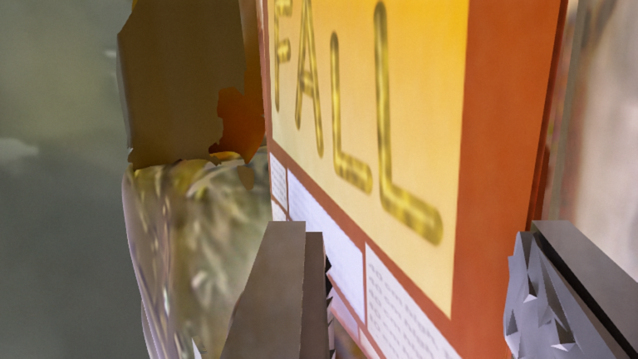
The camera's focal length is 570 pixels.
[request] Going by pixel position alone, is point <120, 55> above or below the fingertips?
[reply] above
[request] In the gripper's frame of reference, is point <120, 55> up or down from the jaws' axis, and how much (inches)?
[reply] down: 1.1 inches
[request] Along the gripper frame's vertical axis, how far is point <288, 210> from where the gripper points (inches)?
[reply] down: 2.7 inches
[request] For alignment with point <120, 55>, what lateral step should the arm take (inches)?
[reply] left: 5.8 inches
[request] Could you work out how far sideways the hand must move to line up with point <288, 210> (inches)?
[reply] left: 1.0 inches
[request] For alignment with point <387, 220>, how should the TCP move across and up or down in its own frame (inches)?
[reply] right: 0.2 inches, down: 1.0 inches
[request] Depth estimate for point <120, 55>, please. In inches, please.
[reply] approx. 15.4 inches
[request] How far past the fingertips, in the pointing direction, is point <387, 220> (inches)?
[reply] approx. 2.8 inches
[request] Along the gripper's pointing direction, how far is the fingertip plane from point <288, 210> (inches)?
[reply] approx. 6.8 inches
